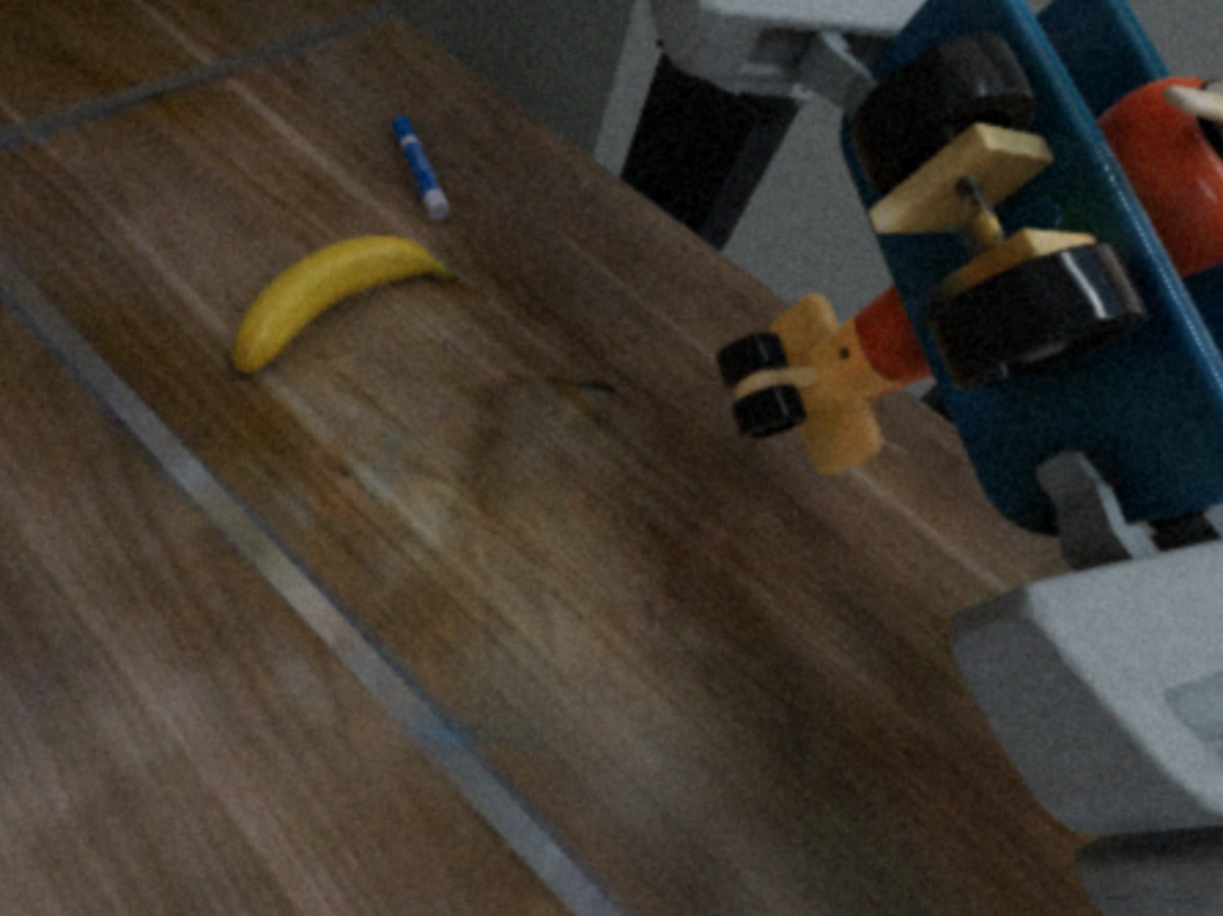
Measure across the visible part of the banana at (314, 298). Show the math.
True span ~ 15.6 cm
Opposite edges: (236, 334), (424, 249)
Span in the image = sqrt((424 - 236)**2 + (334 - 249)**2) = 206 px
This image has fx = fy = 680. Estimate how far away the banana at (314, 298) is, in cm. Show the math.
Depth = focal length * true span / span in the image = 680 * 15.6 / 206 = 51.5 cm
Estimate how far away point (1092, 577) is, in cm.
22.0
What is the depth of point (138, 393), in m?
0.454
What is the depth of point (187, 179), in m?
0.563
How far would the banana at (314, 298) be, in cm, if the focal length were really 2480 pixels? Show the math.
Depth = focal length * true span / span in the image = 2480 * 15.6 / 206 = 187.8 cm
